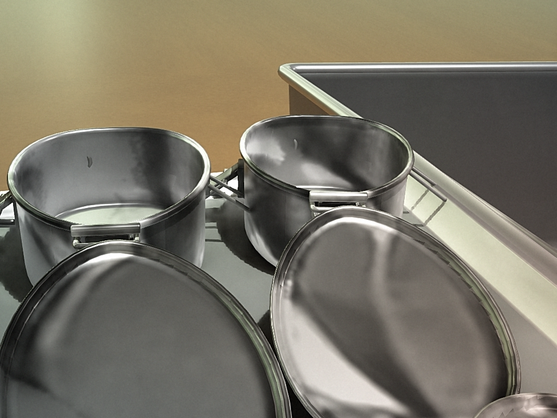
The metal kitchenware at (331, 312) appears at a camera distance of 381 mm.
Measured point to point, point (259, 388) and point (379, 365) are 62 mm apart.
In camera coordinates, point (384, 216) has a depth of 427 mm.
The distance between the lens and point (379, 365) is 359 mm.
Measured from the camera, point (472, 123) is 1542 mm away.
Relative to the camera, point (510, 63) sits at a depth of 1511 mm.
